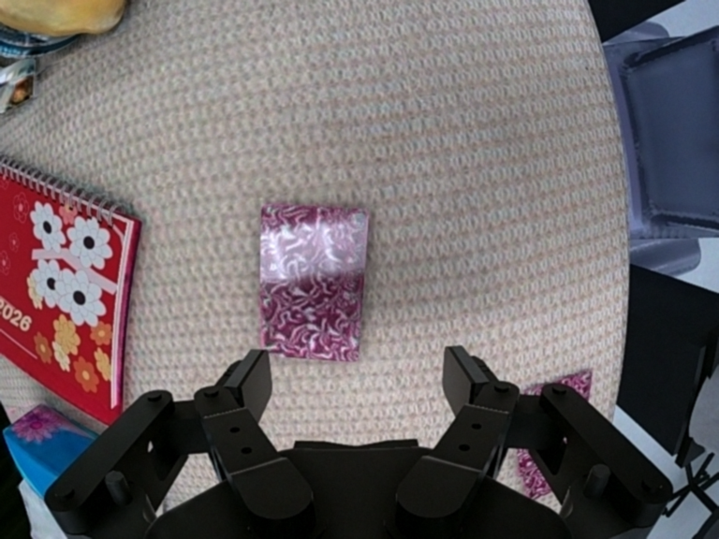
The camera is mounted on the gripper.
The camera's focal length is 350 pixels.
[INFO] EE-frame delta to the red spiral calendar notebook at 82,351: 0.191 meters left / 0.021 meters down / 0.039 meters forward
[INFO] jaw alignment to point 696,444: 0.367 meters right / 0.158 meters down
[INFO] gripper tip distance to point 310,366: 0.065 meters
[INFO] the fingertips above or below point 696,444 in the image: above
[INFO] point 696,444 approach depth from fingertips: 0.048 meters
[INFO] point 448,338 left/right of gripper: right
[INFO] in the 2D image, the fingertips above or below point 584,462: above
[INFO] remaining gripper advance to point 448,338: 0.053 meters
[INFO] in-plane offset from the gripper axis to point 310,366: 0.028 meters left / 0.025 meters down
